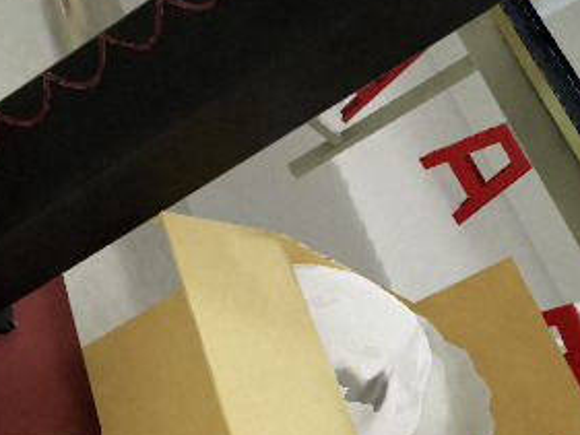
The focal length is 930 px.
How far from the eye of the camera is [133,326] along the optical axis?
1292 millimetres

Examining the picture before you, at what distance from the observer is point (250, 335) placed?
1064mm

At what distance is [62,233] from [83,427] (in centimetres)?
30.1

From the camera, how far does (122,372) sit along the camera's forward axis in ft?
4.200

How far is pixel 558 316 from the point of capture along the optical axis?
2.884 m

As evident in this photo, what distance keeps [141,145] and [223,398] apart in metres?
0.273

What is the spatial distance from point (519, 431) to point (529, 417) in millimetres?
29

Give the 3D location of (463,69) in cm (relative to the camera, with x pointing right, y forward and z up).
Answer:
(48.5, 255.5, 41.5)

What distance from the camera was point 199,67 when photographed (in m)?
0.929

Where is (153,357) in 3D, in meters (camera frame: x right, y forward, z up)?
(-0.179, 1.263, -0.184)

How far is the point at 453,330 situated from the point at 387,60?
2.508ft

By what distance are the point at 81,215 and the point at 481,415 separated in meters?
0.687

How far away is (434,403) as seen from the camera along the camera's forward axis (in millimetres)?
1331

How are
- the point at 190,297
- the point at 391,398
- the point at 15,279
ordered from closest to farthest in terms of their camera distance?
the point at 190,297
the point at 15,279
the point at 391,398

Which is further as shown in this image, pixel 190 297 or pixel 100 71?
pixel 190 297

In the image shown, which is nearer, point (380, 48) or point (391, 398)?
point (380, 48)

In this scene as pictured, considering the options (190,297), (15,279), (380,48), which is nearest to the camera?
(380,48)

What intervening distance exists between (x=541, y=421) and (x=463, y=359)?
0.232 metres

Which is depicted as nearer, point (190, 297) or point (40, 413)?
point (190, 297)

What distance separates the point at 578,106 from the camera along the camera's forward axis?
150.3 cm

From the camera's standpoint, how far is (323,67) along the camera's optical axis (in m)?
0.943

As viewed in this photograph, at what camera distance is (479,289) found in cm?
163.0

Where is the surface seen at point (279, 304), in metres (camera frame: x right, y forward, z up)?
(-0.012, 1.136, -0.103)
